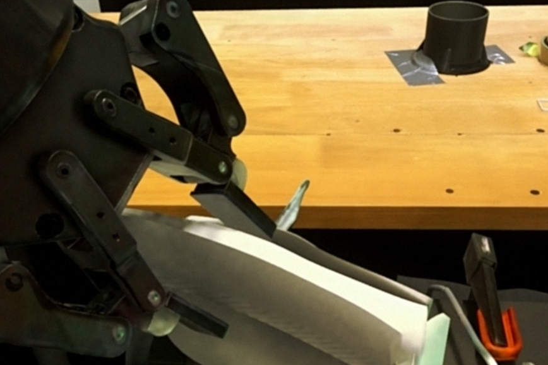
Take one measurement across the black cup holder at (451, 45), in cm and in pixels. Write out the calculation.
Physical span ≈ 7.9 cm
Opposite edges: (423, 39), (484, 38)
Apparent span = sqrt((484 - 423)^2 + (39 - 38)^2) = 61 px
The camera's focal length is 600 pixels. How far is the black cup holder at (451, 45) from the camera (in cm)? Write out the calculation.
Distance = focal length * physical span / apparent span = 600 * 7.9 / 61 = 77.7 cm
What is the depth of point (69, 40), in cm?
19.0
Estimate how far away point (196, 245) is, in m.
0.24
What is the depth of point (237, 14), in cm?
102.0
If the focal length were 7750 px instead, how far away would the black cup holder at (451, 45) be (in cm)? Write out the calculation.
Distance = focal length * physical span / apparent span = 7750 * 7.9 / 61 = 1003.7 cm
